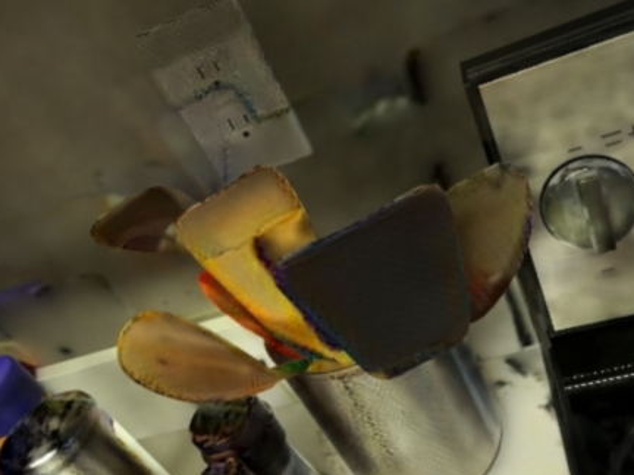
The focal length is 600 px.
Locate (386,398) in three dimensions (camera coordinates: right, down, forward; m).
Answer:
(0.043, 0.099, 0.368)

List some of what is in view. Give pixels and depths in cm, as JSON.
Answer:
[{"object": "wooden spoon", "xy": [192, 355], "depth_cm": 32.4}, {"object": "black spatula", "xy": [389, 301], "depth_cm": 28.3}]

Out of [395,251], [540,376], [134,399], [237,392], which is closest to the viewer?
[395,251]

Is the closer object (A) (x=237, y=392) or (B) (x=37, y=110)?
(A) (x=237, y=392)

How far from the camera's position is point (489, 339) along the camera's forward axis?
0.506 meters

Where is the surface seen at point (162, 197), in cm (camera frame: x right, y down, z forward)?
(-11.1, -2.9, 44.7)

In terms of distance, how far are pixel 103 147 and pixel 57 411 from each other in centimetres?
20.6

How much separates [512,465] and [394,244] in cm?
25.9

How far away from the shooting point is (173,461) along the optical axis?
1.971 feet

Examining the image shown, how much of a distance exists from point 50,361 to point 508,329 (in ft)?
1.492

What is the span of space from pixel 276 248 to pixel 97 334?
37.2cm

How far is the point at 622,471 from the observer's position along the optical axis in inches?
15.34

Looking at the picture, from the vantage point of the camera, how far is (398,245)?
26.4 centimetres

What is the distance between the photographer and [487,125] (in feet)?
1.044

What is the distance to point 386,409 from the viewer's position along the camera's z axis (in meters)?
0.373

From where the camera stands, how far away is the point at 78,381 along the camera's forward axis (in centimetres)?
60.7

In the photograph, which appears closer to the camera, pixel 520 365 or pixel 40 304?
pixel 520 365

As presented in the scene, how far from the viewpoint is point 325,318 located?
0.278 meters
